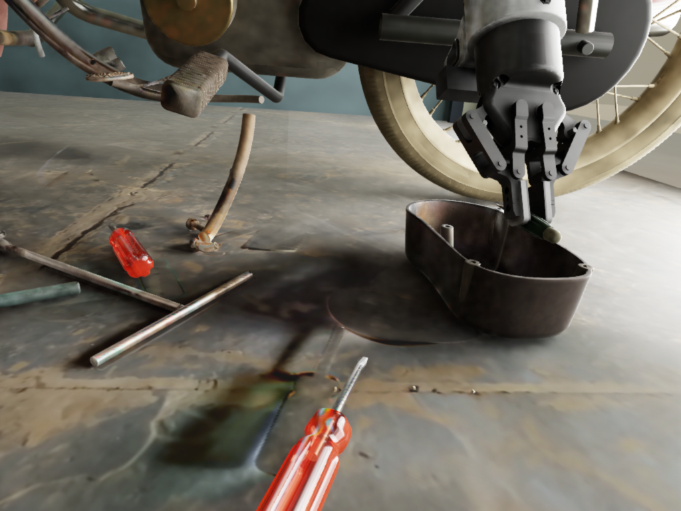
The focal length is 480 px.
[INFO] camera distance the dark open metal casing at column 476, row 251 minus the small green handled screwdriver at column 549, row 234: 21.6 cm
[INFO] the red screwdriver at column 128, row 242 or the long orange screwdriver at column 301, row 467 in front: The long orange screwdriver
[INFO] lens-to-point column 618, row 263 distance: 63.9 cm
